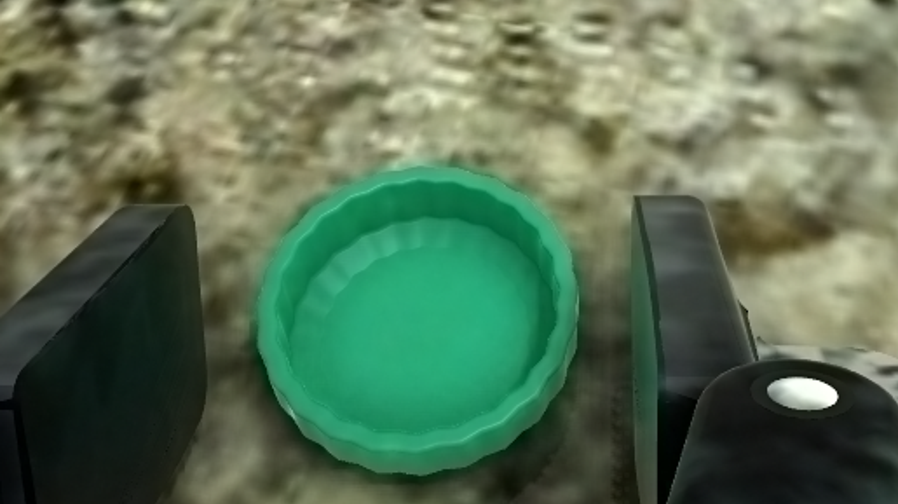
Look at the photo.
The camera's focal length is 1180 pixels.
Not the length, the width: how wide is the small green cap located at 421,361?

approximately 3.1 centimetres

